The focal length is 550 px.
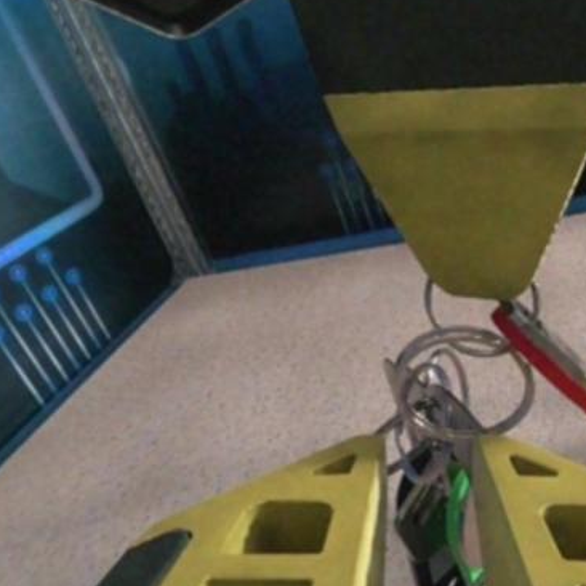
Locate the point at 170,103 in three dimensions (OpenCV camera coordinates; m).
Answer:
(-0.164, -0.258, 0.738)

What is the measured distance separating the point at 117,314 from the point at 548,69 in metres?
0.742

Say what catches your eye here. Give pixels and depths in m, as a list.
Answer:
- red key tag (530, 340): 0.079 m

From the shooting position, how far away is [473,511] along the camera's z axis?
0.141 meters

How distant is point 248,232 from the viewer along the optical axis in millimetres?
812

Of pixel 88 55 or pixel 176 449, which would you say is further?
pixel 88 55

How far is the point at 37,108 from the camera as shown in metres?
0.673

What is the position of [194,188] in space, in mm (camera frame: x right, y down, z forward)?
(-140, -154, 803)

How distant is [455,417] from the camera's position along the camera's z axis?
0.365ft

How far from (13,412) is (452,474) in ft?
1.920

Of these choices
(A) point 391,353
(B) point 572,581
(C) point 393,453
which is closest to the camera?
(B) point 572,581

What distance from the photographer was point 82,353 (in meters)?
0.704

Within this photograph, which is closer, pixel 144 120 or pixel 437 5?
pixel 437 5

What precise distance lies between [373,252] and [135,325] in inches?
13.33

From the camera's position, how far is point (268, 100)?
683 millimetres

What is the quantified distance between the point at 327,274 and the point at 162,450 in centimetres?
26.2

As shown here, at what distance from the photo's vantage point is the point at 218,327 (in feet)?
2.091

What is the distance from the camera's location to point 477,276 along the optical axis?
8.3 centimetres
